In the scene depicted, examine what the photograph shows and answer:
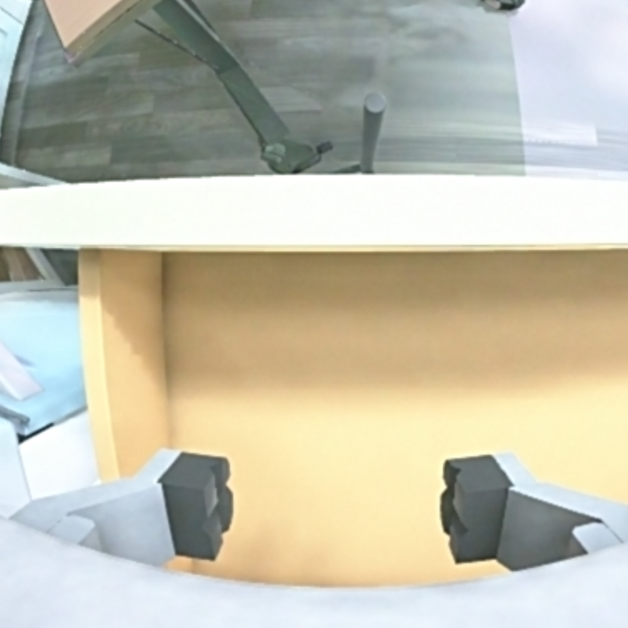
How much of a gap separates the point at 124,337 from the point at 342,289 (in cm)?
9.3

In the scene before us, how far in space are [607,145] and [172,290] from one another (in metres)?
1.149

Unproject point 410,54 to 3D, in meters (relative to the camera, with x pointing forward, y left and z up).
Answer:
(0.885, -0.234, 0.634)

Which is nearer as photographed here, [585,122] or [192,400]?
[192,400]

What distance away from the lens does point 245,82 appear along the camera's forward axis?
2.796 feet

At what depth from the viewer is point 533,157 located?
0.891 meters

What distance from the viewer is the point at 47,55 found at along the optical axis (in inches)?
38.31

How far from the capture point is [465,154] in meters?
0.908

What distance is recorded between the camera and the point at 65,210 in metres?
0.115

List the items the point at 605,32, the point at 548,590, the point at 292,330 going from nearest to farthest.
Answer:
1. the point at 548,590
2. the point at 292,330
3. the point at 605,32

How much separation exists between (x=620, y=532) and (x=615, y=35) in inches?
54.44

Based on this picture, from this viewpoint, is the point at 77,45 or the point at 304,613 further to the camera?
the point at 77,45

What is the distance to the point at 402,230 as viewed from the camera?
106mm

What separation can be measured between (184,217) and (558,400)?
0.596 feet

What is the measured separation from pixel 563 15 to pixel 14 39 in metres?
1.625

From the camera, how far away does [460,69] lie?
2.881ft

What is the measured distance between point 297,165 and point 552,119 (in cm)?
66.2

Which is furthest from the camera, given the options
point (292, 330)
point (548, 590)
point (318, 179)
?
point (292, 330)

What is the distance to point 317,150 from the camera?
91.8 centimetres

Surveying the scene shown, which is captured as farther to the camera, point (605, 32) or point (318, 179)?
point (605, 32)

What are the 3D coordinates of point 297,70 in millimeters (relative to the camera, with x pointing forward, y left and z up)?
(918, 50, 589)

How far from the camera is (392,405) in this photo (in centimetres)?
18.7

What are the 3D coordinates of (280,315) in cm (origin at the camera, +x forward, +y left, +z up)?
(18.6, 1.5, -0.1)
